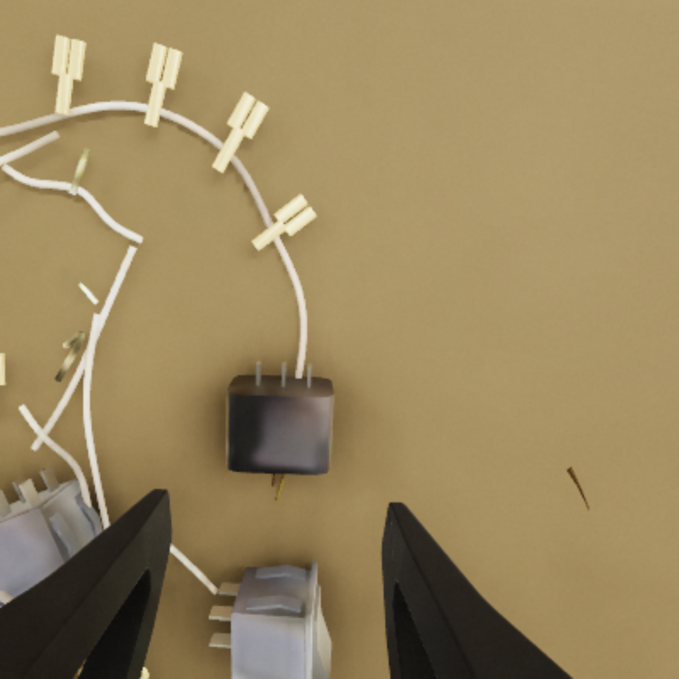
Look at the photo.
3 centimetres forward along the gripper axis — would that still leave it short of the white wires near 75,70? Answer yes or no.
Yes

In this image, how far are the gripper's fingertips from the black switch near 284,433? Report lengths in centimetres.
Approx. 2.9 centimetres

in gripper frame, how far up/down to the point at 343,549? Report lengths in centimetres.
5.1 centimetres down

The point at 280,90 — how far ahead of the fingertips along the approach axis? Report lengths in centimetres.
Approx. 7.5 centimetres

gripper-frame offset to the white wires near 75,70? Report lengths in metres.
0.054 metres left, 0.083 metres up, 0.069 metres forward

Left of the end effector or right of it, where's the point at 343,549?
Right

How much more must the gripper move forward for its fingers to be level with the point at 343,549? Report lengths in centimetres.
Approx. 3.7 centimetres

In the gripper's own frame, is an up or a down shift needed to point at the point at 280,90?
Up

